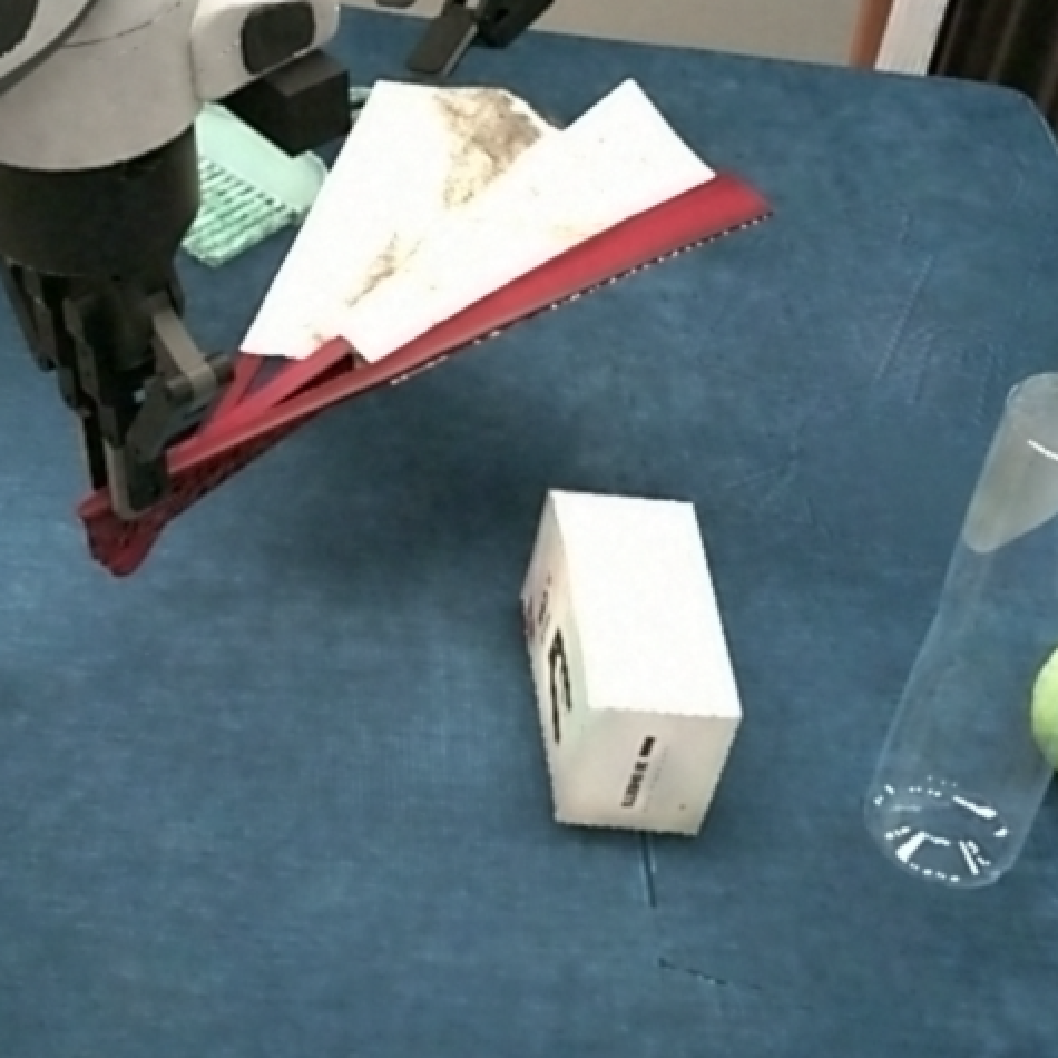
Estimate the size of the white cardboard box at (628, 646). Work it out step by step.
Real size: about 14.1 cm
Edge pixels: (603, 494), (659, 830)
Apparent size = sqrt((659 - 603)^2 + (830 - 494)^2) = 341 px
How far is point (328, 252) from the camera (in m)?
1.125
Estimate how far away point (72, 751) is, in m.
1.007
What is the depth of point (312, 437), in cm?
119.5
